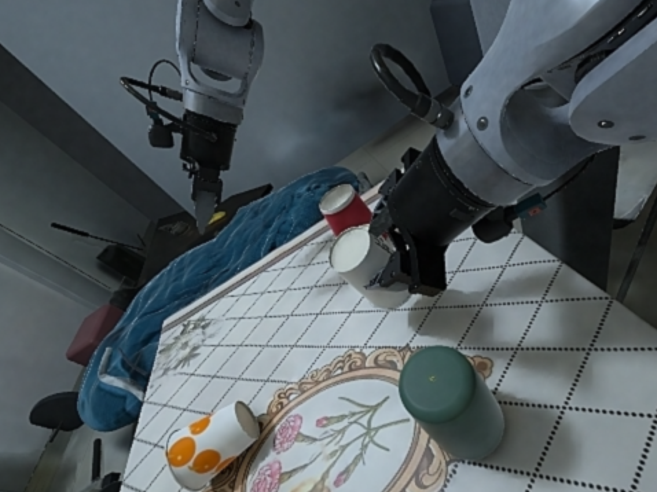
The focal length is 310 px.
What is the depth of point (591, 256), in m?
0.569
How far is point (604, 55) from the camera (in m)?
0.122
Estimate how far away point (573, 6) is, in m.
0.117
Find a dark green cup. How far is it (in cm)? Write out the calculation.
Position in the image: (468, 432)
Endpoints: (422, 428), (481, 378)
Size in pixels = sqrt((481 - 422)^2 + (428 - 378)^2) = 77 px
Physical size: about 6.0 cm
Distance = focal length * physical size / size in pixels = 310 * 6.0 / 77 = 24.2 cm
